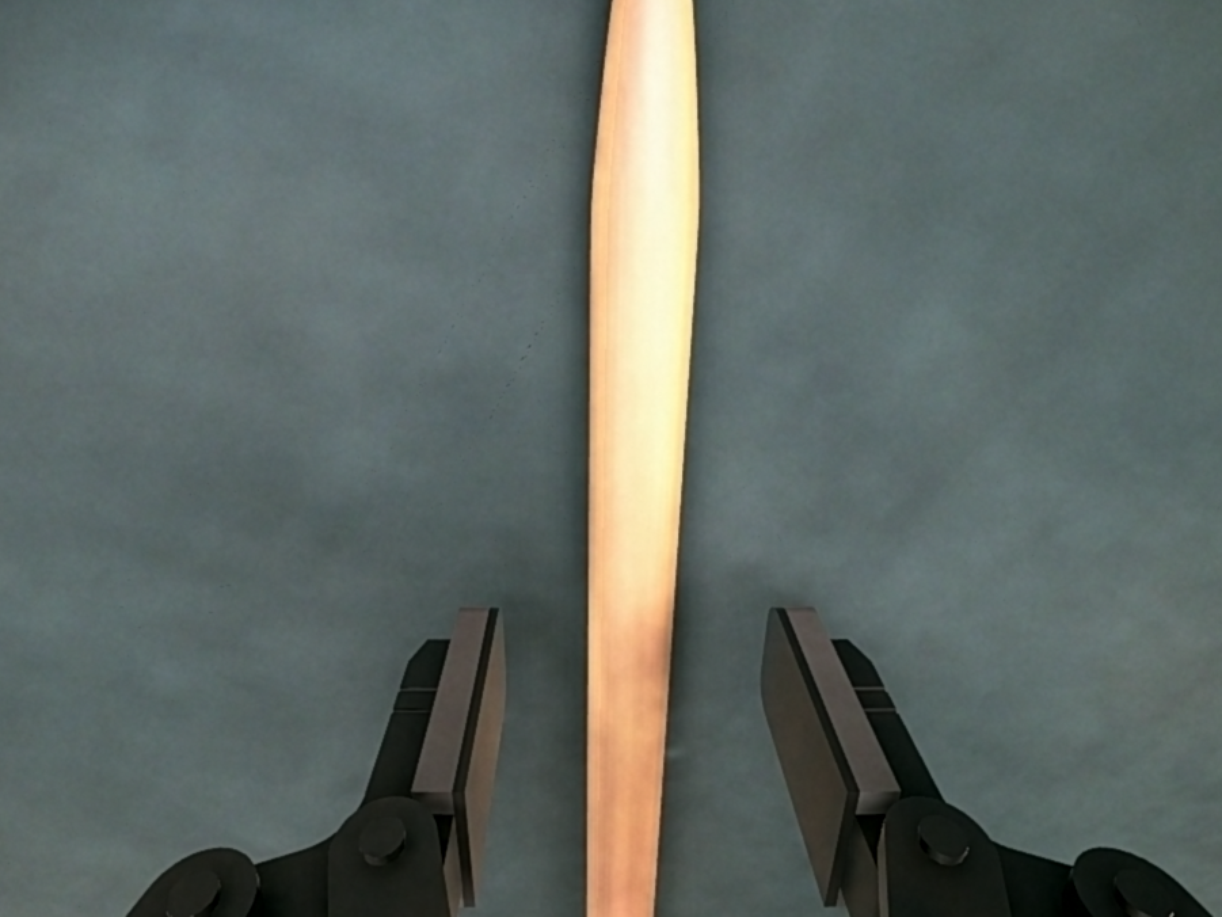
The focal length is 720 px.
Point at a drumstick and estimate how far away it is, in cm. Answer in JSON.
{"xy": [627, 685], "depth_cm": 12.7}
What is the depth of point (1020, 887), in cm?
8.2
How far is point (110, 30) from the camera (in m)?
0.10
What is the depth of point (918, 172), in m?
0.11
